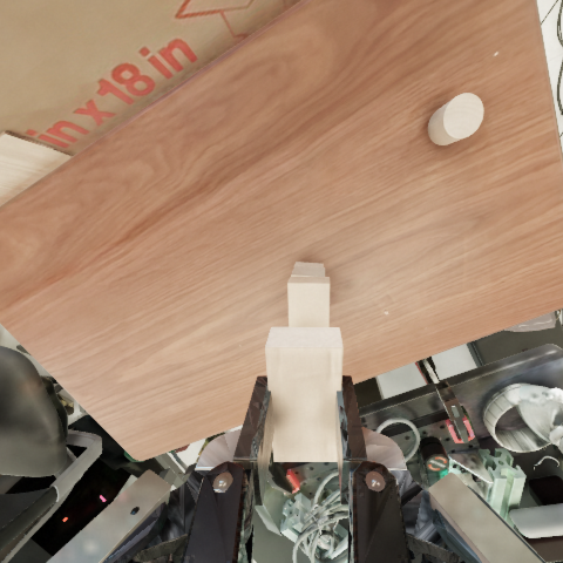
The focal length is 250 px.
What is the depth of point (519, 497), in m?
0.335
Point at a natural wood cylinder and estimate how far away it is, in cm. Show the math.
Location: (467, 122)
Edge pixels: (445, 104), (467, 137)
Size in the image = sqrt((467 - 445)**2 + (137 - 104)**2) = 40 px
Real size ~ 2.8 cm
Distance from the camera = focal length * real size / size in the image = 250 * 2.8 / 40 = 17.5 cm
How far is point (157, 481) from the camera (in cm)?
6.5
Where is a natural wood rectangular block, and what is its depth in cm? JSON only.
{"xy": [305, 375], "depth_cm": 9.6}
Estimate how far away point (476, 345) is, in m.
0.968
